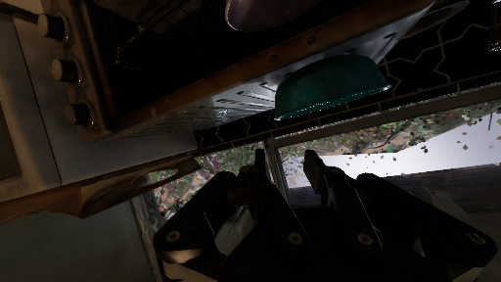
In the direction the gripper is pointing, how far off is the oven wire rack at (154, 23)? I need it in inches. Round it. 4 inches
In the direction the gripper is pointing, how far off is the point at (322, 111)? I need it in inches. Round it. 15 inches
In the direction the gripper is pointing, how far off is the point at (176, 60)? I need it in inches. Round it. 10 inches
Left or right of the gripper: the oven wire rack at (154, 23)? Left
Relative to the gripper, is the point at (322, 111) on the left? No
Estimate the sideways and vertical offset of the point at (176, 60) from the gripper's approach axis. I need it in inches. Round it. Left by 7 inches, then up by 4 inches
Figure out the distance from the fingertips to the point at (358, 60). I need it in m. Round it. 0.10 metres
